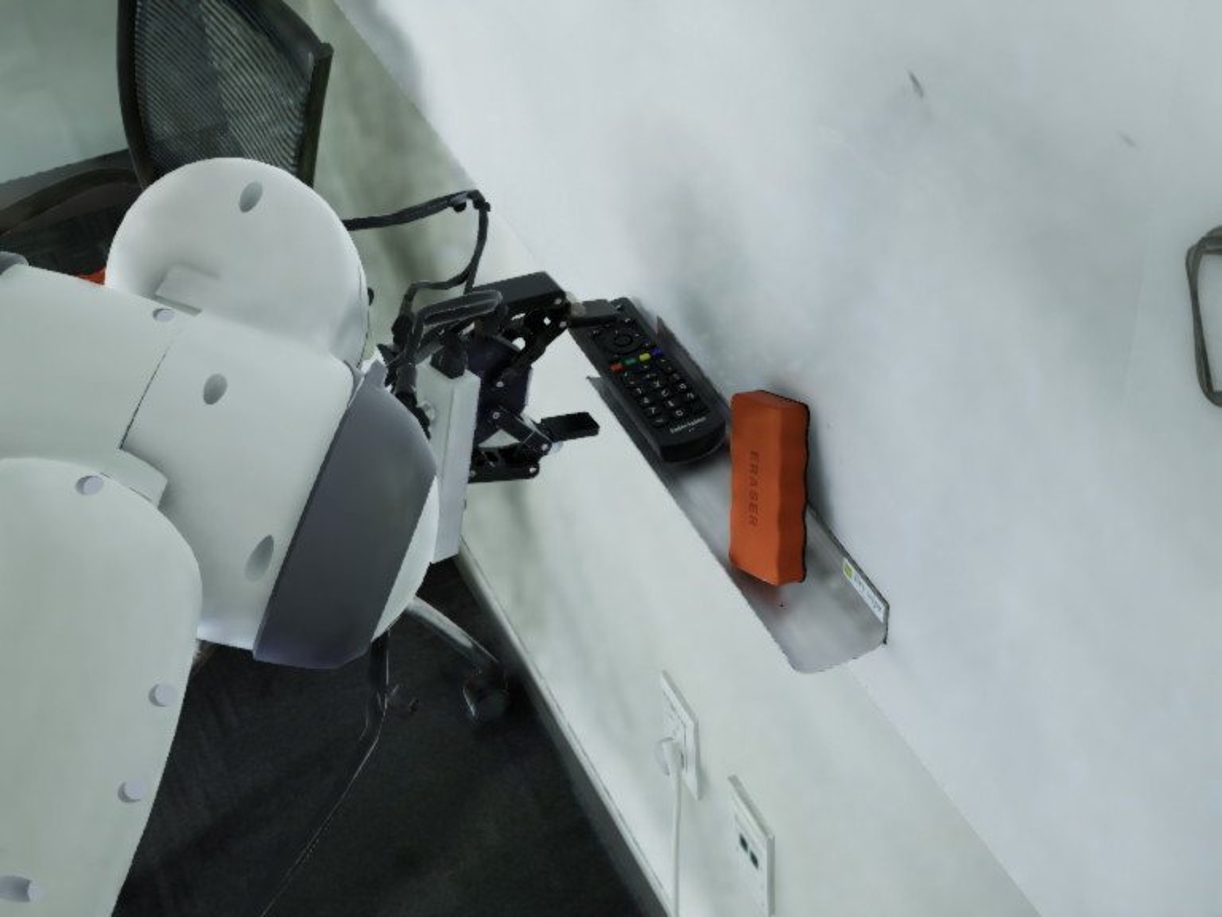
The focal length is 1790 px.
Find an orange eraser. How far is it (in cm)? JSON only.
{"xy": [770, 489], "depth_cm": 106.3}
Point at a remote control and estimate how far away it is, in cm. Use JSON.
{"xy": [670, 394], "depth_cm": 120.1}
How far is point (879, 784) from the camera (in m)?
1.222
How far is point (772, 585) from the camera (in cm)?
110.3
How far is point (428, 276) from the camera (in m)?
2.048
